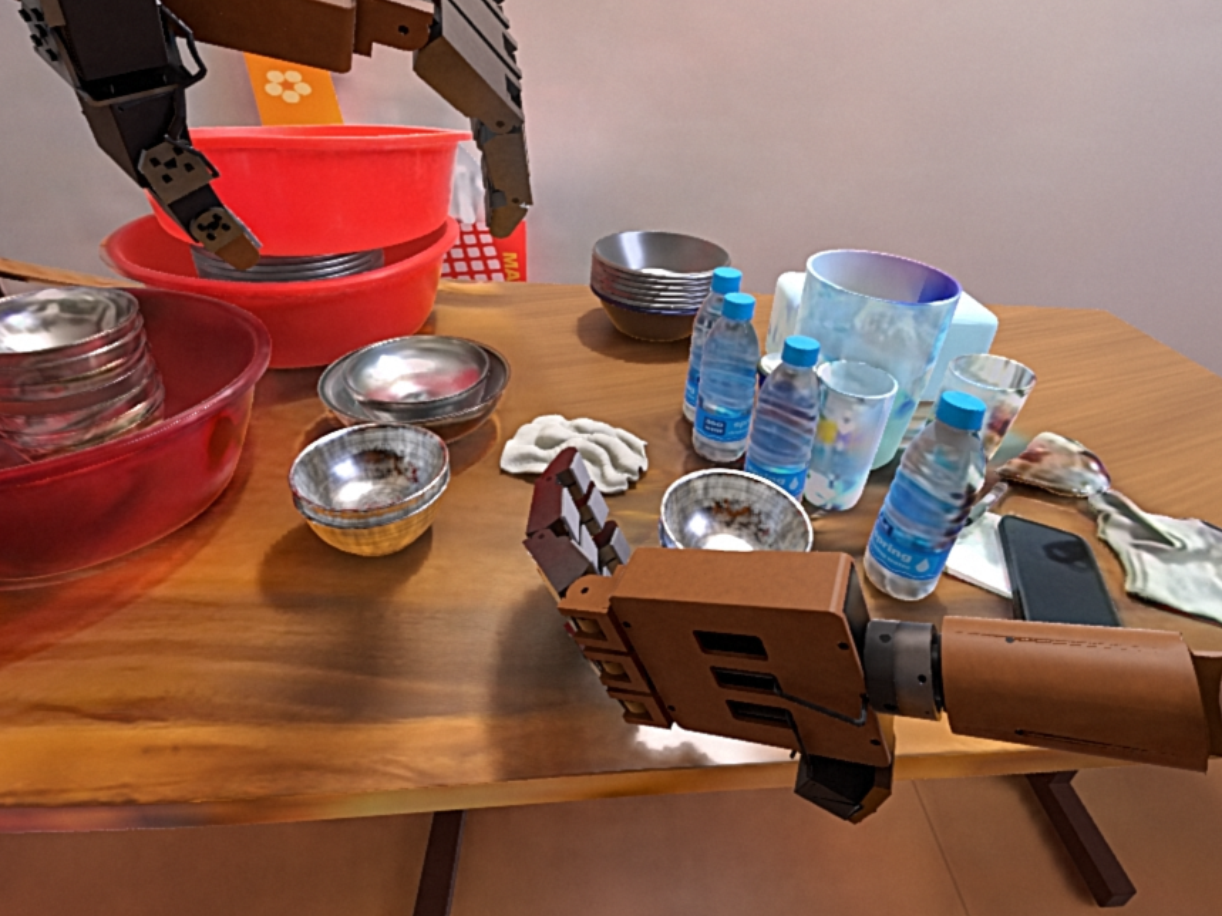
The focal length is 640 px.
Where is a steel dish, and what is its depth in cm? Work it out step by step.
Location: (653, 248)
Opposite edges: (594, 255), (729, 255)
Span in the image = 729 - 594 = 135 px
Actual span ≈ 19.8 cm
Depth = focal length · actual span / span in the image = 640 · 19.8 / 135 = 93.9 cm
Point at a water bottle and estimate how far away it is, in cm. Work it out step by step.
Location: (730, 342)
Opposite edges: (718, 460), (738, 293)
Span in the image = √((738 - 718)² + (460 - 293)²) = 168 px
Actual span ≈ 17.6 cm
Depth = focal length · actual span / span in the image = 640 · 17.6 / 168 = 67.0 cm
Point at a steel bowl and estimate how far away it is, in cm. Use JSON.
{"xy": [352, 490], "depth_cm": 54.7}
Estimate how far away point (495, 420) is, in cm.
71.0
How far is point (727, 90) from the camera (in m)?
1.323
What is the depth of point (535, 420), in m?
0.701
